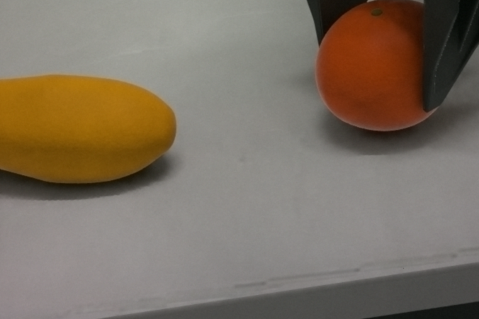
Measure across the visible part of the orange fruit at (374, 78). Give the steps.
True span ≈ 7.0 cm
Edges: (364, 2), (381, 130)
Apparent span = sqrt((381 - 364)^2 + (130 - 2)^2) = 129 px
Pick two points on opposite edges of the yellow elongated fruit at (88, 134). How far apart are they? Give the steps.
True span ≈ 5.7 cm
Edges: (88, 76), (88, 182)
Apparent span = 182 - 76 = 106 px
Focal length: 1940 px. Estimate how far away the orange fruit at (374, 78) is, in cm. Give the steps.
Depth = focal length * true span / apparent span = 1940 * 7.0 / 129 = 105.3 cm
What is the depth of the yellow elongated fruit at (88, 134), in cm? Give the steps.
Depth = focal length * true span / apparent span = 1940 * 5.7 / 106 = 104.3 cm
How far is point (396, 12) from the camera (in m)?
1.038
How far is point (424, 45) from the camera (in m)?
1.012
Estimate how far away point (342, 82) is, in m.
1.031
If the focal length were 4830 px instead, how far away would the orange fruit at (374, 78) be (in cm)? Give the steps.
Depth = focal length * true span / apparent span = 4830 * 7.0 / 129 = 262.1 cm
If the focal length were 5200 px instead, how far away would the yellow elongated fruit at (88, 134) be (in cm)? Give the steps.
Depth = focal length * true span / apparent span = 5200 * 5.7 / 106 = 279.6 cm
